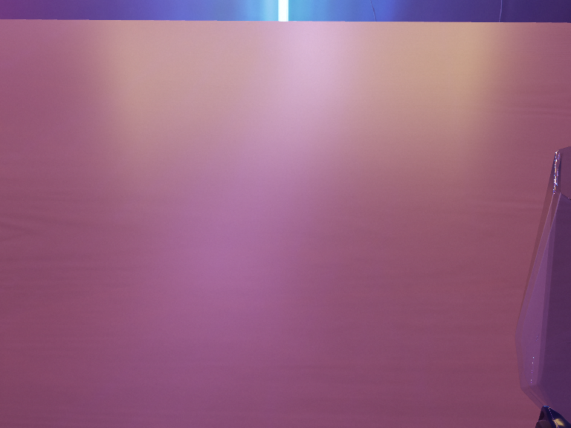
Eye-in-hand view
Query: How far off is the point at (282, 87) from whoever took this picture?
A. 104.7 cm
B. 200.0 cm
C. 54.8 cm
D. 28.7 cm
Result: C
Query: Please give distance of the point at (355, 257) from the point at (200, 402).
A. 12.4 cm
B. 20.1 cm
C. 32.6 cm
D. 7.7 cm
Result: A
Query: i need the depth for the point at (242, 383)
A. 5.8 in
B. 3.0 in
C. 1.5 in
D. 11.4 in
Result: D
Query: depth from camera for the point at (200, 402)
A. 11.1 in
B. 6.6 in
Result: A
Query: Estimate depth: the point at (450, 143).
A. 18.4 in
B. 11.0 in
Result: A
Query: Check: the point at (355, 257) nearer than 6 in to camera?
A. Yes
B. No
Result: B
